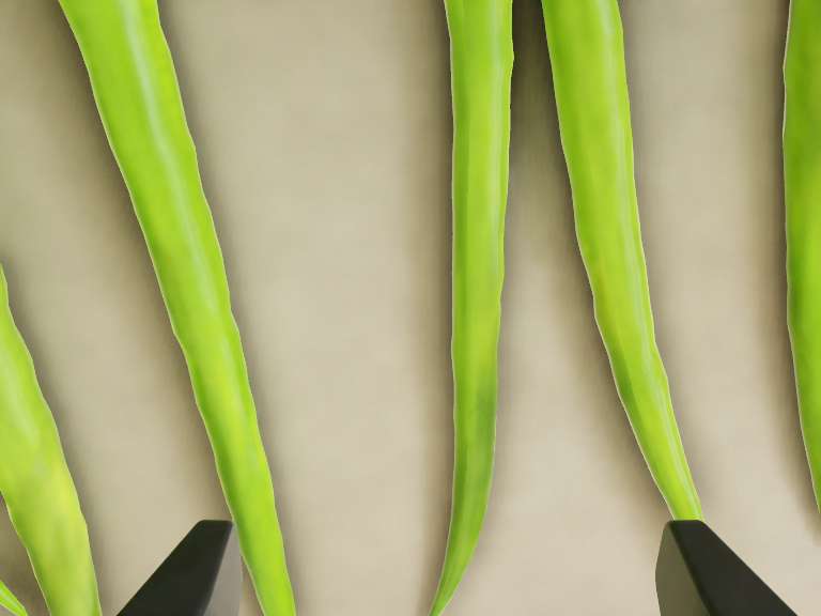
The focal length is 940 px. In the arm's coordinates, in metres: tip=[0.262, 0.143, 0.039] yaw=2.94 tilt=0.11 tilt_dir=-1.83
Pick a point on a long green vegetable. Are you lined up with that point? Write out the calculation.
Long green vegetable: at (477, 66)
Going straight down, the gripper lands at: (426, 191)
Offset right in the image ≈ 0.011 m
Offset up in the image ≈ 0.032 m
Image right, in the arm's axes = (cos(yaw), sin(yaw)) = (cos(2.94), sin(2.94)) = (-0.980, 0.200)
Image up, in the arm's axes = (-sin(yaw), cos(yaw)) = (-0.200, -0.980)
Move = offset right × image right + offset up × image up = 0.011 × (-0.980, 0.200) + 0.032 × (-0.200, -0.980) = (-0.017, -0.029) m
New position = tip + move = (0.262, 0.143) + (-0.017, -0.029) = (0.245, 0.114) m
Length of the move = √((-0.017)² + (-0.029)²) = 0.034 m
Lined up (within 0.02 m)? 0.034 ≥ 0.02, so no
